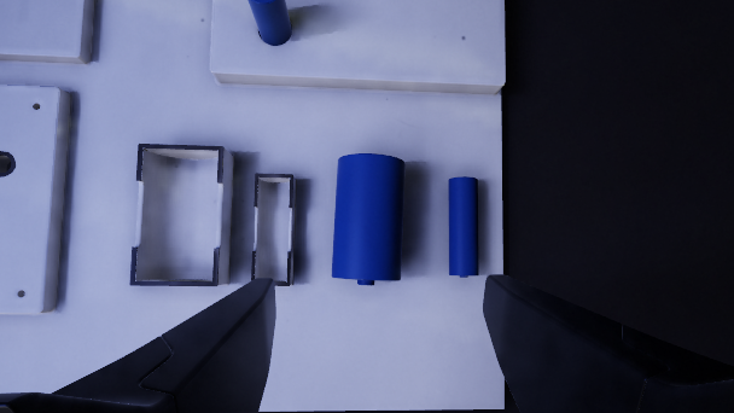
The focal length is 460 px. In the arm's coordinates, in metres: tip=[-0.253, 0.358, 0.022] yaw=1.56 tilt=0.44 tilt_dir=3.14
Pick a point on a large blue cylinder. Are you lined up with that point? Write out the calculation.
Large blue cylinder: pixel (359, 204)
Going straight down, the gripper lands at: (361, 281)
Offset right in the image: about -0.001 m
Offset up in the image: about 0.035 m
Image right, in the arm's axes = (cos(yaw), sin(yaw)) = (cos(1.56), sin(1.56)) = (0.011, 1.000)
Image up, in the arm's axes = (-sin(yaw), cos(yaw)) = (-1.000, 0.011)
Move = offset right * image right + offset up * image up = -0.001 * (0.011, 1.000) + 0.035 * (-1.000, 0.011) = (-0.035, -0.001) m
New position = tip + move = (-0.253, 0.358) + (-0.035, -0.001) = (-0.288, 0.357) m
Length of the move = sqrt((-0.035)^2 + (-0.001)^2) = 0.035 m
Lined up (within 0.02 m)? 0.035 >= 0.02, so no
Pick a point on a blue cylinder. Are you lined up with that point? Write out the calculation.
Blue cylinder: pixel (466, 207)
Going straight down, the gripper lands at: (361, 281)
Offset right in the image: about 0.053 m
Offset up in the image: about 0.036 m
Image right, in the arm's axes = (cos(yaw), sin(yaw)) = (cos(1.56), sin(1.56)) = (0.011, 1.000)
Image up, in the arm's axes = (-sin(yaw), cos(yaw)) = (-1.000, 0.011)
Move = offset right * image right + offset up * image up = 0.053 * (0.011, 1.000) + 0.036 * (-1.000, 0.011) = (-0.035, 0.053) m
New position = tip + move = (-0.253, 0.358) + (-0.035, 0.053) = (-0.288, 0.411) m
Length of the move = sqrt((-0.035)^2 + 0.053^2) = 0.064 m
Lined up (within 0.02 m)? 0.064 >= 0.02, so no
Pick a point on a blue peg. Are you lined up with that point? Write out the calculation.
Blue peg: pixel (279, 33)
Going straight down, the gripper lands at: (361, 281)
Offset right in the image: about -0.038 m
Offset up in the image: about 0.119 m
Image right, in the arm's axes = (cos(yaw), sin(yaw)) = (cos(1.56), sin(1.56)) = (0.011, 1.000)
Image up, in the arm's axes = (-sin(yaw), cos(yaw)) = (-1.000, 0.011)
Move = offset right * image right + offset up * image up = -0.038 * (0.011, 1.000) + 0.119 * (-1.000, 0.011) = (-0.119, -0.037) m
New position = tip + move = (-0.253, 0.358) + (-0.119, -0.037) = (-0.372, 0.321) m
Length of the move = sqrt((-0.119)^2 + (-0.037)^2) = 0.125 m
Lined up (within 0.02 m)? 0.125 >= 0.02, so no
